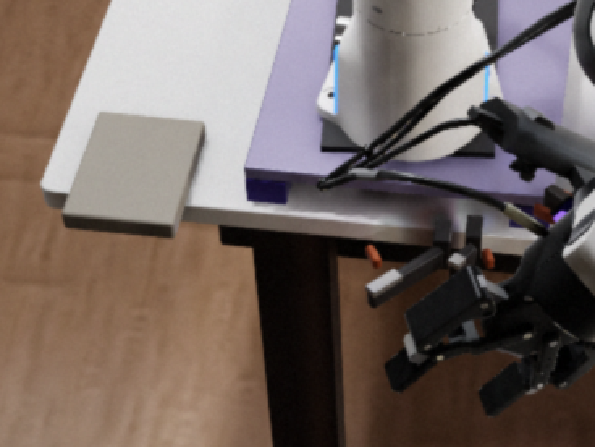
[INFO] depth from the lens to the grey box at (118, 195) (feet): 5.3
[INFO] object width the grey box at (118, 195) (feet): 0.4
